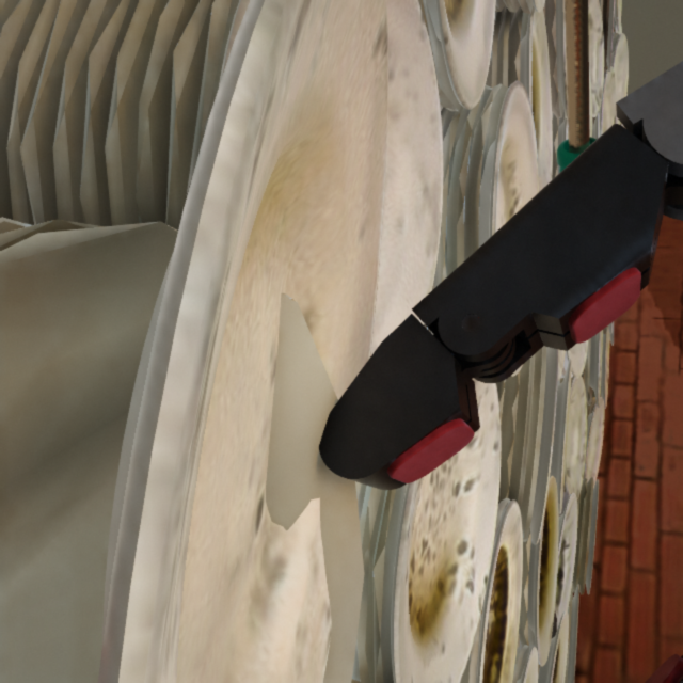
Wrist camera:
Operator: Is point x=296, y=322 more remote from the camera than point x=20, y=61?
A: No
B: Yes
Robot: A
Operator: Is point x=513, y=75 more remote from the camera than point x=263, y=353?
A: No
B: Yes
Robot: B
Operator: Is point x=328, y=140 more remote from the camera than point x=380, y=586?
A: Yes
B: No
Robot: B
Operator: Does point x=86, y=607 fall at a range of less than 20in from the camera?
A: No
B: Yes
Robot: B
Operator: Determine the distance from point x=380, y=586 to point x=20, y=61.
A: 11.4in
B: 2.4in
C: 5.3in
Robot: A
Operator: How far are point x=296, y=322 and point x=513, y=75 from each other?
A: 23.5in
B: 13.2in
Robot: A
